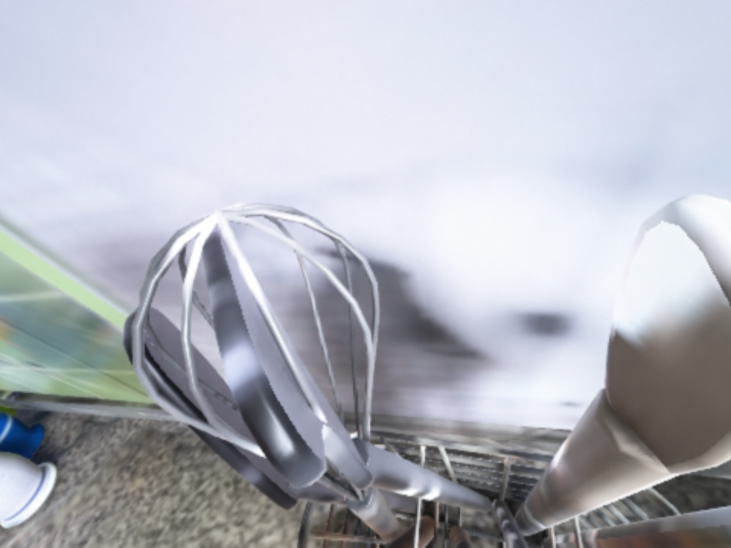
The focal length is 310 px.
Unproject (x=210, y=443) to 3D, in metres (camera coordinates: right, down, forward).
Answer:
(-0.048, 0.052, 0.095)

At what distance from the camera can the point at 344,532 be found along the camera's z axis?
17.9 centimetres

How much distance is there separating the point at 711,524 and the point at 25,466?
550 millimetres

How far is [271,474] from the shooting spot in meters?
0.115

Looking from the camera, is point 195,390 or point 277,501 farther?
point 277,501

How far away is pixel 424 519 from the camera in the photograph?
0.223 meters

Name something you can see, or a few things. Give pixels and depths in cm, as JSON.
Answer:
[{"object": "wire utensil basket", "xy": [466, 469], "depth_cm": 18.1}, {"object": "oval-headed utensil", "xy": [692, 277], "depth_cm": 3.0}, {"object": "whisk", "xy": [150, 286], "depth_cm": 5.6}]

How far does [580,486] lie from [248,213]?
0.092m

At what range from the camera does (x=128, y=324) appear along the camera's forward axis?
0.090 meters

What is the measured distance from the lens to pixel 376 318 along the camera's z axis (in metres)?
0.084

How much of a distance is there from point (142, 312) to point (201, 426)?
1.22 inches

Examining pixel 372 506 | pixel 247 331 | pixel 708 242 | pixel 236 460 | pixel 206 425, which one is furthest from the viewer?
pixel 372 506

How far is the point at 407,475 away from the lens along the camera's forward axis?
0.336 ft

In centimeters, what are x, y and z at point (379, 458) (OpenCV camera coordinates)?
(0.4, 5.3, 8.7)

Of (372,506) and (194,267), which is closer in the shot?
(194,267)

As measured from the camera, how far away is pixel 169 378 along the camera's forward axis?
8.8 centimetres

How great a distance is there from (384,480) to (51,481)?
19.02 inches

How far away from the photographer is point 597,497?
6.5cm
